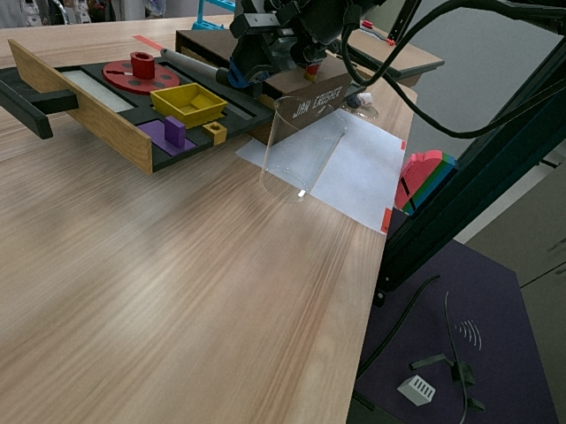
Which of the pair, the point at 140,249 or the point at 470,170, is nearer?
the point at 140,249

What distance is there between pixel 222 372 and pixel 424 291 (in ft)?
1.753

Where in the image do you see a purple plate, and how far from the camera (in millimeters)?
(165,140), 247 millimeters

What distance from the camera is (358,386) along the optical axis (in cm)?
41.4

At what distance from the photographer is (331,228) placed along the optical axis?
12.03 inches

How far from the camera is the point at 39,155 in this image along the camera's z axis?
25.7cm

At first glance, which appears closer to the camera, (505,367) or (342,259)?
(342,259)

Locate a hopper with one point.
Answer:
(188, 96)

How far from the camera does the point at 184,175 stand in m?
0.296

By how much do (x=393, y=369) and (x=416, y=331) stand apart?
0.099 metres

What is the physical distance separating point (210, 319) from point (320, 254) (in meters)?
0.122

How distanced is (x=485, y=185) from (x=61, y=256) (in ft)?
1.560

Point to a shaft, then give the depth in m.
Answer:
[221,73], 0.307 m

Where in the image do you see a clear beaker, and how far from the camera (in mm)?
[304,145], 254 mm

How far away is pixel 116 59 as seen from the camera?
0.429 metres

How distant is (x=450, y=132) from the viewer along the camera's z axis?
22.6cm

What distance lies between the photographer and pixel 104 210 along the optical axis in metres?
0.237

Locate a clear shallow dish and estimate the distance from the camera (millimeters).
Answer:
(363, 113), 569 millimeters

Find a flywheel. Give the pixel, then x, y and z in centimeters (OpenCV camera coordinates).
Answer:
(147, 76), at (-14.8, -14.8, 30.2)

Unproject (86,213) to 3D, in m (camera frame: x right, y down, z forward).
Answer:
(-0.164, 0.001, 0.230)

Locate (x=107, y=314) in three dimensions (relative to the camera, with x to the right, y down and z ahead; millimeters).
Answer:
(-116, 68, 183)

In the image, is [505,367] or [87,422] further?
[505,367]

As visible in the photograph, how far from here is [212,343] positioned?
19.0 centimetres
